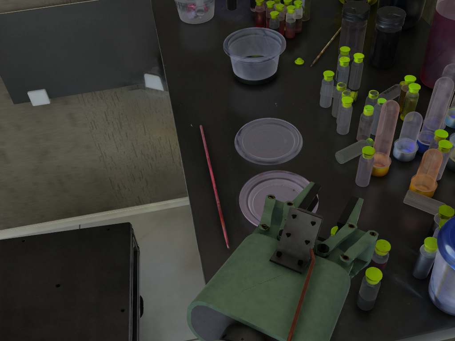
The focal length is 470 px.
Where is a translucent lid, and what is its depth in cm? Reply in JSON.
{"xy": [268, 136], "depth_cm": 71.3}
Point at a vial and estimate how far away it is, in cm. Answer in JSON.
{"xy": [362, 301], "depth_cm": 49.8}
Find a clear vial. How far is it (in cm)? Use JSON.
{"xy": [428, 204], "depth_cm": 58.4}
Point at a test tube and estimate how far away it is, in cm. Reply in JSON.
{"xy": [437, 112], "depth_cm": 61.7}
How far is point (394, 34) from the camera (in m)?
0.771
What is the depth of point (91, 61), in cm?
131.1
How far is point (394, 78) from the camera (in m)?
0.795
